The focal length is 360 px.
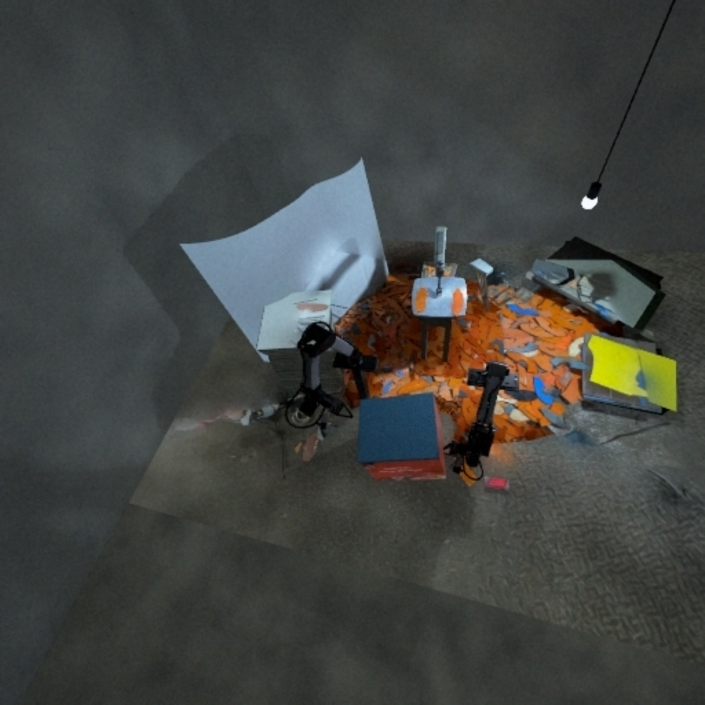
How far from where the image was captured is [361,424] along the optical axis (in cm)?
164.9

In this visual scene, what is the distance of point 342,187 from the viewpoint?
6.146 ft

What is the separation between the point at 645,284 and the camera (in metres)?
1.985

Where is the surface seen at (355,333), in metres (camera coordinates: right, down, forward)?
(0.021, -0.116, 2.255)

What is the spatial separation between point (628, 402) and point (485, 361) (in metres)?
0.683

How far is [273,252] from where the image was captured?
5.873ft

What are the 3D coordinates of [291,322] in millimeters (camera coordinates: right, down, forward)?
(-317, -153, 1873)

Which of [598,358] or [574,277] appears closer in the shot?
[598,358]

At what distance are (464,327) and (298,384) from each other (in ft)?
3.438

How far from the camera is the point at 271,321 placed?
74.73 inches

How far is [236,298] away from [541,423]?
1.704 m

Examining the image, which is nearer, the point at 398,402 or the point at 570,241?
the point at 398,402

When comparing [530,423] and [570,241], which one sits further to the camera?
[570,241]

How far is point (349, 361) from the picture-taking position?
5.570 ft

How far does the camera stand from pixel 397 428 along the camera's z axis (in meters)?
1.587

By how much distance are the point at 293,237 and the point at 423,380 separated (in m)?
1.037

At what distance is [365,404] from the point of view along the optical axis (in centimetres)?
170.1
